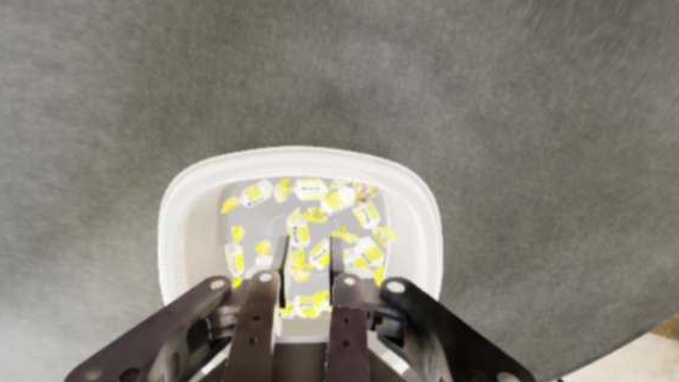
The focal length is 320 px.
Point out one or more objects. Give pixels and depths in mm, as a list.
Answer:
- yellow sweet [297, 222]: 233 mm

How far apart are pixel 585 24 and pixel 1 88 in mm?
385

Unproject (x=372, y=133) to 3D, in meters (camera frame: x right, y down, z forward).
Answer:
(0.023, -0.041, 0.224)

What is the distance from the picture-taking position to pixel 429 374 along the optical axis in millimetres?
114

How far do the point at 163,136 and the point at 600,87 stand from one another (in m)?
0.30

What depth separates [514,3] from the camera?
199 millimetres

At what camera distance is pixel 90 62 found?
198 mm

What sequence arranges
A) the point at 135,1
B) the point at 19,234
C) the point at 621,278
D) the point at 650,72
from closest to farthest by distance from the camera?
the point at 135,1 → the point at 650,72 → the point at 19,234 → the point at 621,278

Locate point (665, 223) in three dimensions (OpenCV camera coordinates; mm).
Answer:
(247, 24, 259)

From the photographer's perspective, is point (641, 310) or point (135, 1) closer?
point (135, 1)

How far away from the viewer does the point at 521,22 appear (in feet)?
0.67

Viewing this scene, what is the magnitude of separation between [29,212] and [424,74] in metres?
0.31

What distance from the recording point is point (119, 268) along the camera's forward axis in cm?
25.5

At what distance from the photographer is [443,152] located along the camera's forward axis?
23.1cm

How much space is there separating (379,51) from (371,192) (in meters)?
0.09

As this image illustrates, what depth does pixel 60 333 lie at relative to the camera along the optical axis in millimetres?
276

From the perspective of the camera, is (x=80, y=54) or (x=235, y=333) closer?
(x=235, y=333)

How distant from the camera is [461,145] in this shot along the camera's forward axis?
230 millimetres
